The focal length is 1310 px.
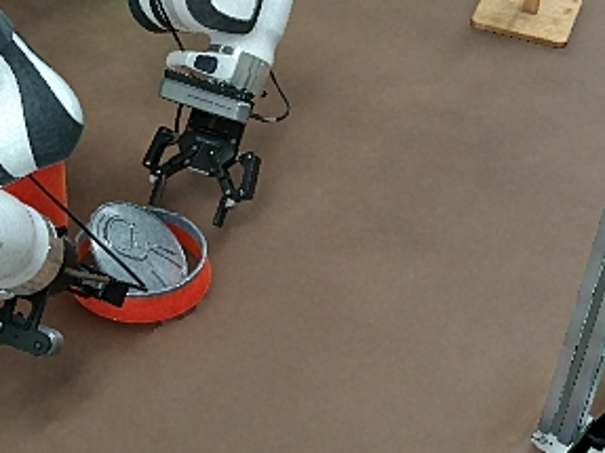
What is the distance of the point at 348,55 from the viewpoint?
2080 mm

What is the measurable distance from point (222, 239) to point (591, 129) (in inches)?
24.37

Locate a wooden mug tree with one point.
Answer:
[532,24]

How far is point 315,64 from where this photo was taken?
2.054 m

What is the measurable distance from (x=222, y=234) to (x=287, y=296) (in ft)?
0.460

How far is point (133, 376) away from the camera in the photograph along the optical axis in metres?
1.516

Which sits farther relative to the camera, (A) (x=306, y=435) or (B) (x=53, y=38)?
(B) (x=53, y=38)

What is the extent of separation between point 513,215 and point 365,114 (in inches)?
11.55

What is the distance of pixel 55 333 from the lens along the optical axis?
1346mm

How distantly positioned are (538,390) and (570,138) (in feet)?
1.769

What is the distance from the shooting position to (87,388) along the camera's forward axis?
58.87 inches

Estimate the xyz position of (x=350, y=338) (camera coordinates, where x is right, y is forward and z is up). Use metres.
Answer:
(0.058, 1.592, -0.135)

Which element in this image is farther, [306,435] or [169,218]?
[169,218]

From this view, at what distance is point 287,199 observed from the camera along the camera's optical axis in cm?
178.8

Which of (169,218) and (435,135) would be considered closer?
(169,218)

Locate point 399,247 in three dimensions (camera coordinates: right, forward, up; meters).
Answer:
(0.127, 1.728, -0.027)

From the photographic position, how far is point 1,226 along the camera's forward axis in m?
1.184

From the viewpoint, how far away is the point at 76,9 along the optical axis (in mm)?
2127
